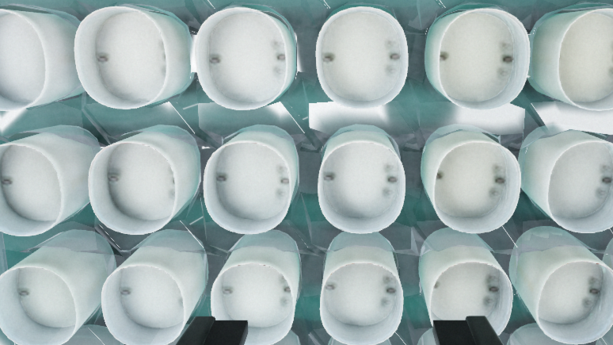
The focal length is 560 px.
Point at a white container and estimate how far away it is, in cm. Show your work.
Location: (370, 319)
Endpoints: (320, 296), (402, 296)
Span in the image = 402 - 320 = 82 px
Real span ~ 2.8 cm
Distance = focal length * real span / span in the image = 560 * 2.8 / 82 = 19.1 cm
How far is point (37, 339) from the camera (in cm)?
19.2
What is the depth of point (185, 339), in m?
0.118
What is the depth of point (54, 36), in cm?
17.3
